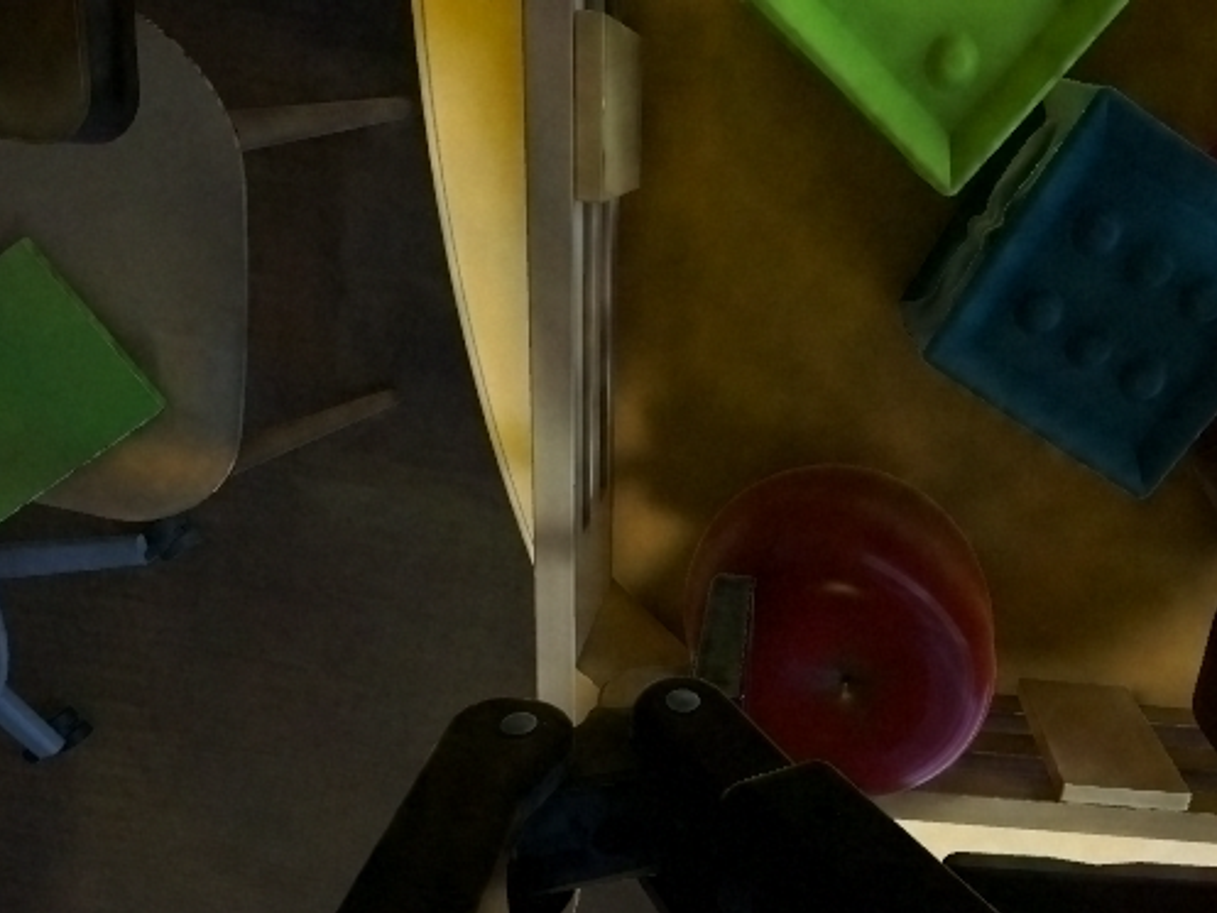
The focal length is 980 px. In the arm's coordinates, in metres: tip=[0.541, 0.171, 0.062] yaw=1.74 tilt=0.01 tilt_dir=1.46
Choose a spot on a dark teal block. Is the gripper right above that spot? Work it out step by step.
Dark teal block: at (1095, 302)
Spot straight below the gripper: (933, 523)
Offset right in the picture ≈ 0.024 m
Offset up in the picture ≈ 0.050 m
Picture right, in the arm's axes = (cos(yaw), sin(yaw)) = (cos(1.74), sin(1.74)) = (-0.168, 0.986)
Picture up, in the arm's axes = (-sin(yaw), cos(yaw)) = (-0.986, -0.168)
Move = offset right × picture right + offset up × picture up = 0.024 × (-0.168, 0.986) + 0.050 × (-0.986, -0.168) = (-0.053, 0.015) m
Target = tip + move = (0.541, 0.171) + (-0.053, 0.015) = (0.488, 0.186) m
Distance to move = √((-0.053)² + 0.015²) = 0.055 m
Lined up (within 0.02 m)? 0.055 ≥ 0.02, so no
